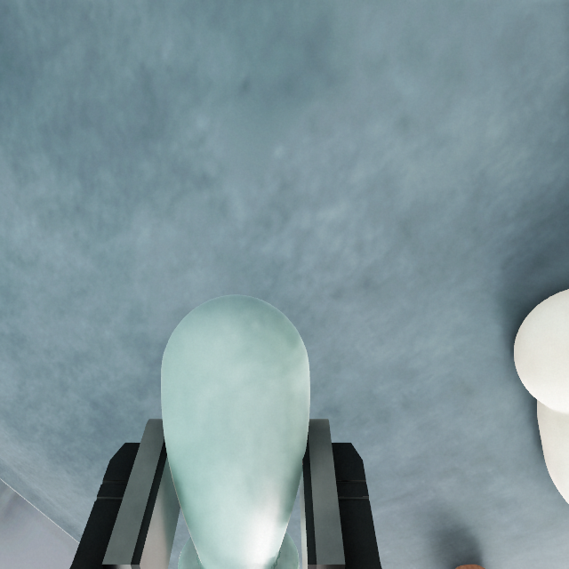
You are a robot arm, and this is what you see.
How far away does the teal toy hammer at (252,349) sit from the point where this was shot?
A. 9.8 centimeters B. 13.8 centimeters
A
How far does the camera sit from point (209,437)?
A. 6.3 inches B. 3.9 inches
B
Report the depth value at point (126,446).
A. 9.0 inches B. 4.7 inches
B
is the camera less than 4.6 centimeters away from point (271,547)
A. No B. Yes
A
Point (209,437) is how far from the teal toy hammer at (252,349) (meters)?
0.019 meters
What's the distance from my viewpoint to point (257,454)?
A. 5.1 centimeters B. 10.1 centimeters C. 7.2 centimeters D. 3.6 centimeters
B
